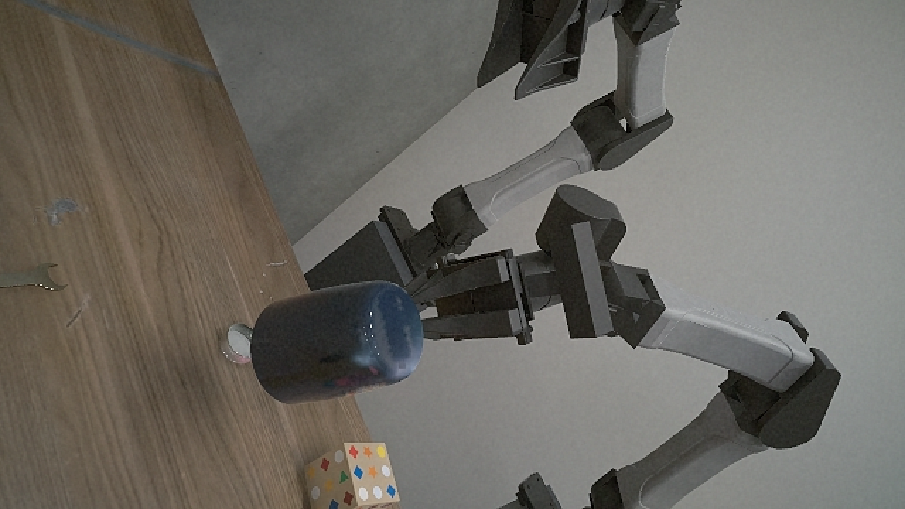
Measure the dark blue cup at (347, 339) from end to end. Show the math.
Actual span ≈ 12.6 cm
Opposite edges: (251, 359), (422, 325)
Apparent span = √((422 − 251)² + (359 − 325)²) = 174 px
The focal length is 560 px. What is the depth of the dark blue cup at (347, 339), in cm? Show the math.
Depth = focal length × actual span ÷ apparent span = 560 × 12.6 ÷ 174 = 40.6 cm
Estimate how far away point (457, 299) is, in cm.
49.9
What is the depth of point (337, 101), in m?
1.303
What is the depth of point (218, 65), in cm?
106.1
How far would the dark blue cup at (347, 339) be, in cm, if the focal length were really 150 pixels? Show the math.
Depth = focal length × actual span ÷ apparent span = 150 × 12.6 ÷ 174 = 10.9 cm
